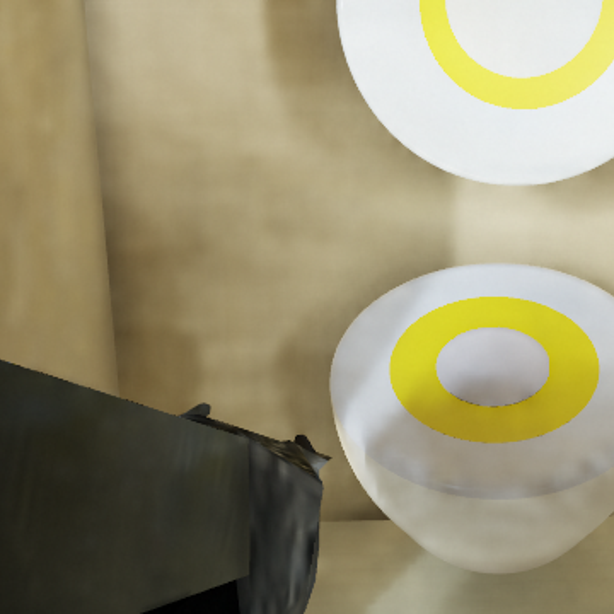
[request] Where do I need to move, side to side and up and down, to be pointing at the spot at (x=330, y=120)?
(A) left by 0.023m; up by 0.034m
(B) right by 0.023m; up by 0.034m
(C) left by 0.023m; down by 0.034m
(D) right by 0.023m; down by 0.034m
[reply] A
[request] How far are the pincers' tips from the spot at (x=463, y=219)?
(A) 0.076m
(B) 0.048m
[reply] B
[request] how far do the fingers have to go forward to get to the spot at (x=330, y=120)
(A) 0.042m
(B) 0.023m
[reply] A
